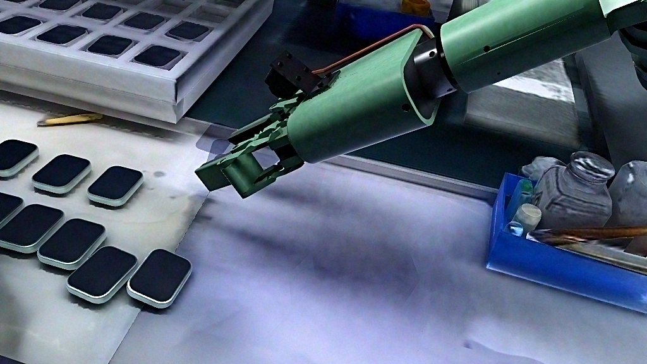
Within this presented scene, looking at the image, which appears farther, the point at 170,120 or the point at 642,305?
the point at 170,120

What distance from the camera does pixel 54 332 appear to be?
0.332 meters

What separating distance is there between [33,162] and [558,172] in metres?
0.507

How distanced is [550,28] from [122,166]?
40.4cm

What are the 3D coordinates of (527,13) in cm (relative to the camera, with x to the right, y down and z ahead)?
(11.0, -9.1, 25.4)

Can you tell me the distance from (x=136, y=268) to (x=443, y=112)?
0.436 meters

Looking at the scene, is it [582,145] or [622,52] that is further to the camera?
[622,52]

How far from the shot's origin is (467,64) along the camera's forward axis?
0.276 metres

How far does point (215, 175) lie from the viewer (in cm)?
38.8

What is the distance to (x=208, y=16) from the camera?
25.01 inches

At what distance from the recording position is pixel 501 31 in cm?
26.2

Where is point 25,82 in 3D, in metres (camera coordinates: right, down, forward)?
(-0.323, -0.108, 0.510)

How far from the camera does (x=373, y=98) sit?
284 millimetres

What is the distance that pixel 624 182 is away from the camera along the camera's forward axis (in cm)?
42.6

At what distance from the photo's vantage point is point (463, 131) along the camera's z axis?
0.599 meters

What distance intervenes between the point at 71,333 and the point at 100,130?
0.859ft

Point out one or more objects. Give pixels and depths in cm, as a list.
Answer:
- blue open-top box [630, 292]: 41.1 cm

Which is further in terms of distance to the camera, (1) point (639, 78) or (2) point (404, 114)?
(1) point (639, 78)
